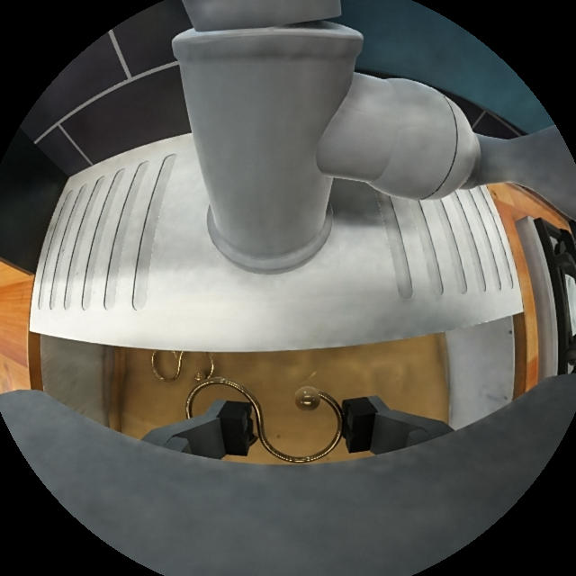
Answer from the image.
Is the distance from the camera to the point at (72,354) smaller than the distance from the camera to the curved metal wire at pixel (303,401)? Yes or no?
no

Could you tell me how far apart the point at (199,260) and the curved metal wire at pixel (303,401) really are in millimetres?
67 mm

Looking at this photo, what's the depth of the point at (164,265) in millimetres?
78 mm

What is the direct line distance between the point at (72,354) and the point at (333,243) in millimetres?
202 mm

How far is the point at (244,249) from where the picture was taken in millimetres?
69 mm

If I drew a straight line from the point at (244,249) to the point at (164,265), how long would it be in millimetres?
38 mm

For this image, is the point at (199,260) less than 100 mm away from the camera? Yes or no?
yes

